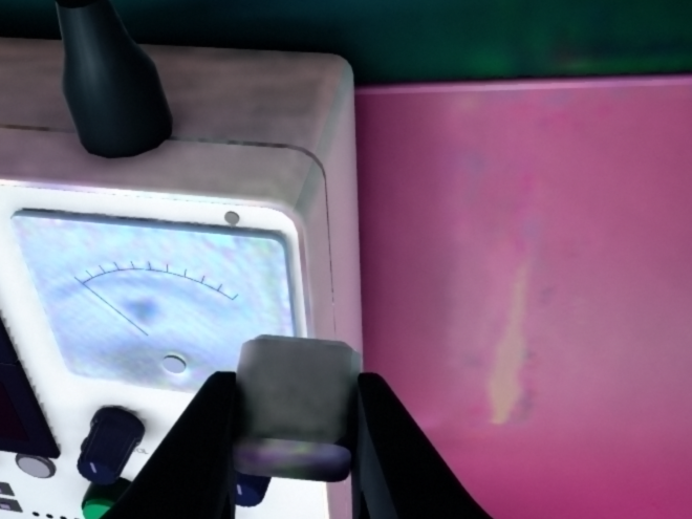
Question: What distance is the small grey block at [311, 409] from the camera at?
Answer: 3.9 in

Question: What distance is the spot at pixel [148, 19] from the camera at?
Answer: 9.1 in

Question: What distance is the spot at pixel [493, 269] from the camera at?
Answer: 10.4 in

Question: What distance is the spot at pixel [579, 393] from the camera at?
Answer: 11.6 in

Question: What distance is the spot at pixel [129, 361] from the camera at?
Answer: 8.3 in

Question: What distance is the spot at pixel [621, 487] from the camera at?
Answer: 12.8 in

